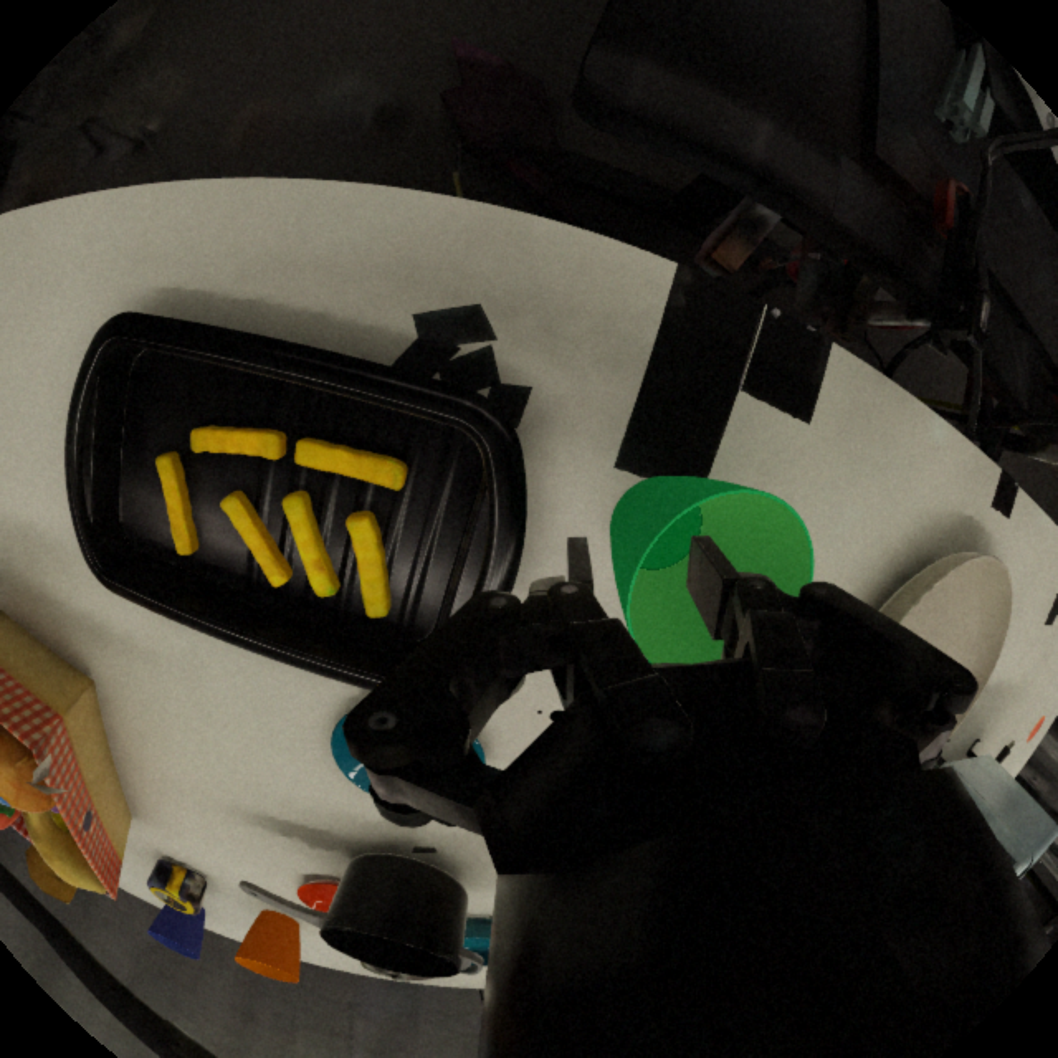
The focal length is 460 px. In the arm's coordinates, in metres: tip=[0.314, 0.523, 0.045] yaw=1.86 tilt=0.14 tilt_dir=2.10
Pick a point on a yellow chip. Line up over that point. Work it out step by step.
Yellow chip: pixel (379, 604)
Going straight down, the gripper lands at: (618, 534)
Gap right in the image ≈ -0.111 m
Gap up in the image ≈ -0.036 m
Image right, in the arm's axes = (cos(yaw), sin(yaw)) = (cos(1.86), sin(1.86)) = (-0.285, 0.958)
Image up, in the arm's axes = (-sin(yaw), cos(yaw)) = (-0.958, -0.285)
Move = gap right × image right + gap up × image up = -0.111 × (-0.285, 0.958) + (-0.036) × (-0.958, -0.285) = (0.066, -0.096) m
Target = tip + move = (0.314, 0.523) + (0.066, -0.096) = (0.380, 0.427) m
Length of the move = √(0.066² + (-0.096)²) = 0.116 m
Lined up before the move (within 0.02 m)? 0.116 ≥ 0.02, so no
